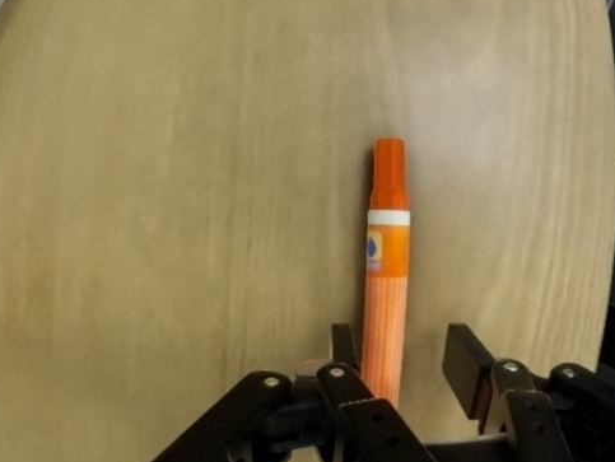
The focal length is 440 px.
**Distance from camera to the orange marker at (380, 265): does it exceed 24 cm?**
Nope.

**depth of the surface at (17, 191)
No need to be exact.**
17 cm.

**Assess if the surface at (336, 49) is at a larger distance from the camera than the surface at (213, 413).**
Yep.

